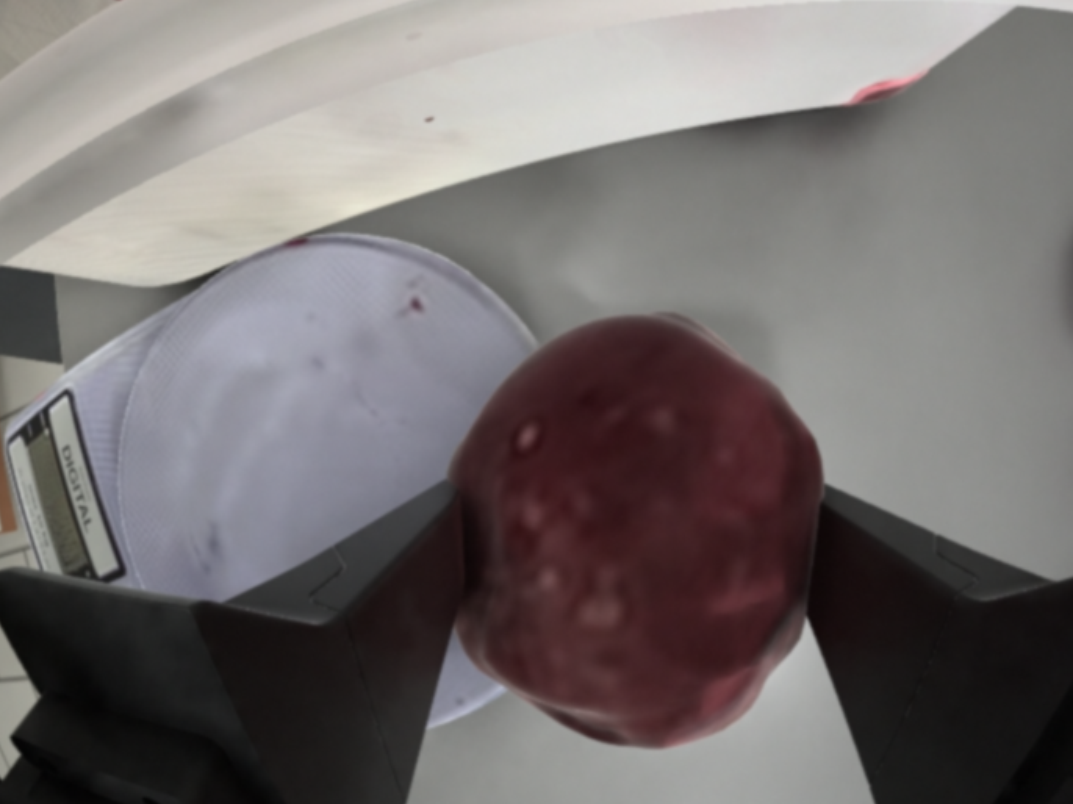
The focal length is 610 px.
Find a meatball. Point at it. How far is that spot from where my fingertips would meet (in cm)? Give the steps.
Where the fingertips would meet: pixel (625, 505), depth ≈ 11.1 cm
Meatball: pixel (657, 512), depth ≈ 8.2 cm
Forward = object depth - fingertip depth = 8.2 - 11.1 = -2.9 cm
Right of the fingertips ≈ 0.2 cm
Down from the fingertips ≈ -0.4 cm
Total distance = sqrt(forward^2 + right^2 + down^2) = sqrt((-2.9)^2 + 0.2^2 + (-0.4)^2) = 2.9 cm
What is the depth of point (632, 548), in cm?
8.0
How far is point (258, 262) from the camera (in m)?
0.15
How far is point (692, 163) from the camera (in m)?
0.20
